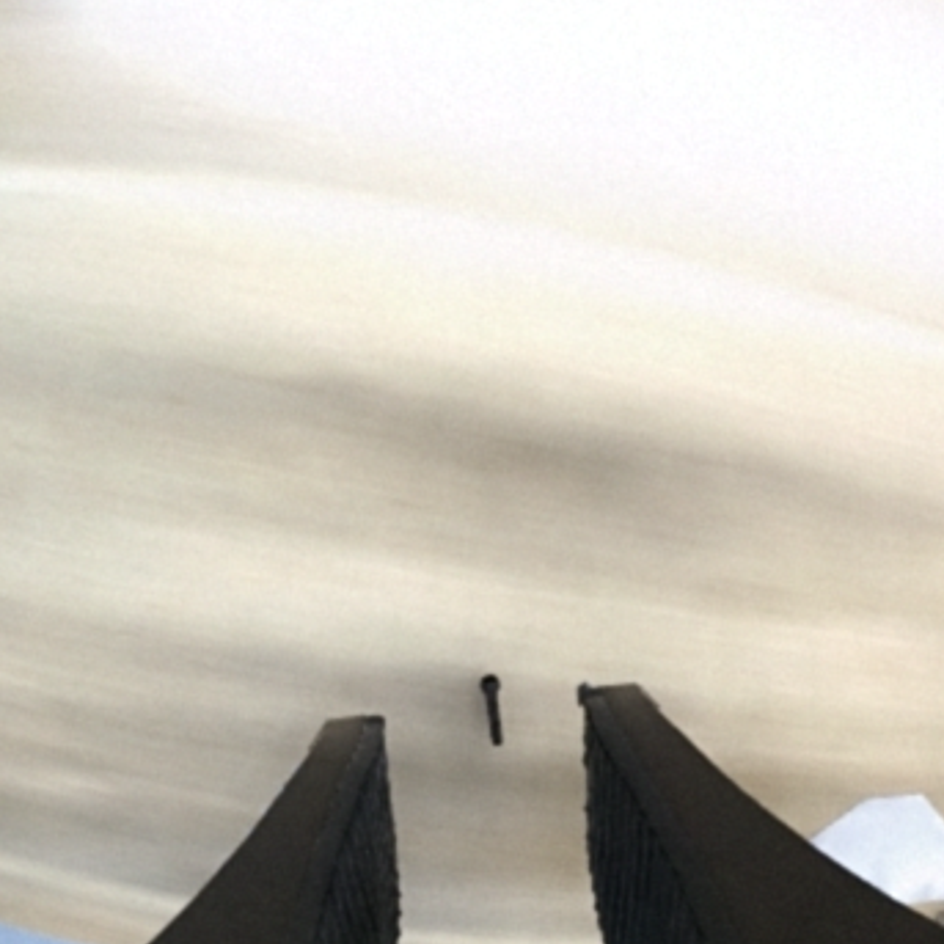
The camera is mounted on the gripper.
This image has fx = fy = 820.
Question: Which way and how far, on each of its three axes, should the hand travel to reach the surface at column 1, row 389 (centimetres)? Reply in plain English.
Answer: Approximately 7.3 cm to the left, 3.7 cm up and 4.0 cm forward.

Question: Calculate the end-effector-frame translation, excluding approach, that aligns the gripper with the surface at column 89, row 141. (in centimetres) Answer in a sentence.
Answer: Jog 5.5 cm to the left and 7.3 cm up.

Question: Going 6 cm along the direction the fingers point: short of the surface at column 89, row 141 still?
Answer: no

